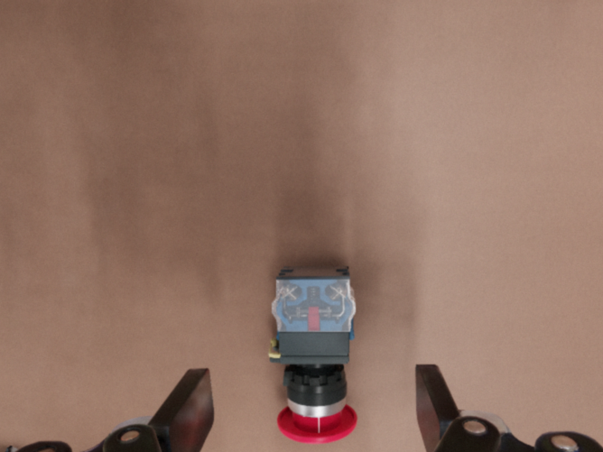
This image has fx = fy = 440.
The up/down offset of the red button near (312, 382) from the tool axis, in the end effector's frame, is 0.7 inches down.
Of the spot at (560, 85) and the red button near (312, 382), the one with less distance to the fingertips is the red button near (312, 382).
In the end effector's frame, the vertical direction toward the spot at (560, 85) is up.
